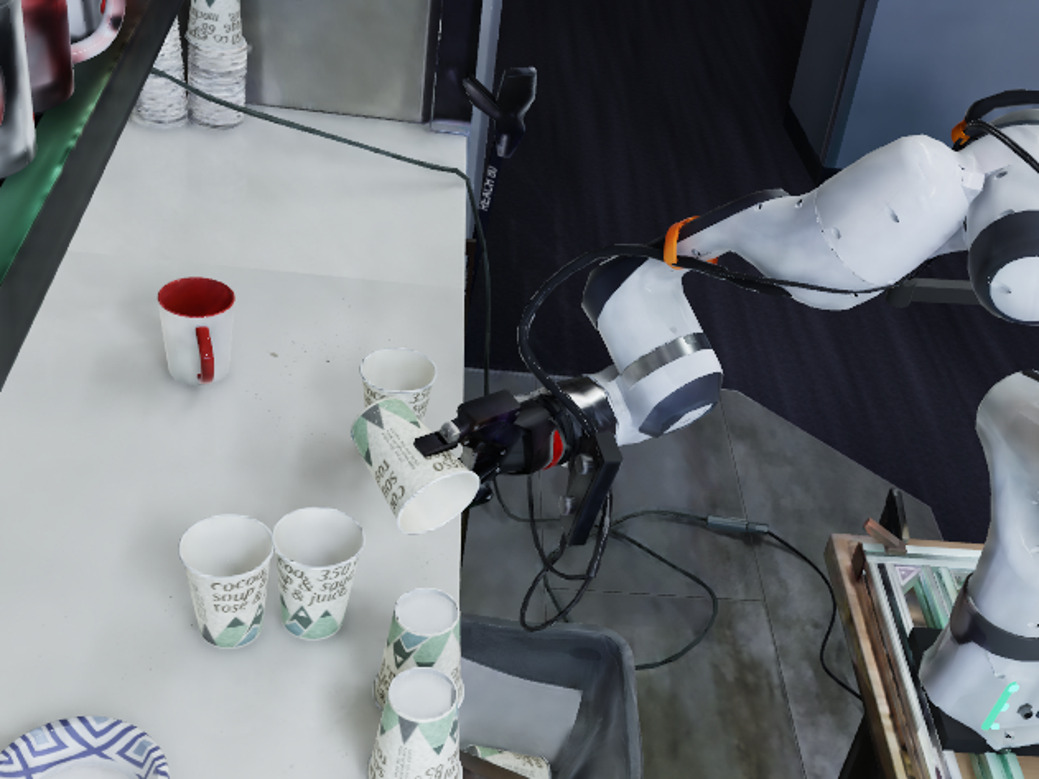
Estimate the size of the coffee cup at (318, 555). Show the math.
Actual size: about 13.5 cm
Edge pixels: (318, 507), (318, 640)
Size in pixels = 640 - 507 = 133 px
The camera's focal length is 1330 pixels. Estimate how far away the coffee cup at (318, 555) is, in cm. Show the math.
Distance = focal length * actual size / size in pixels = 1330 * 13.5 / 133 = 135.0 cm
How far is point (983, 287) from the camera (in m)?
1.089
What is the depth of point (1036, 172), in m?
1.077
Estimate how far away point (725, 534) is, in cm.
292.0
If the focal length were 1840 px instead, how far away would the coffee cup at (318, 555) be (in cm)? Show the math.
Distance = focal length * actual size / size in pixels = 1840 * 13.5 / 133 = 186.8 cm
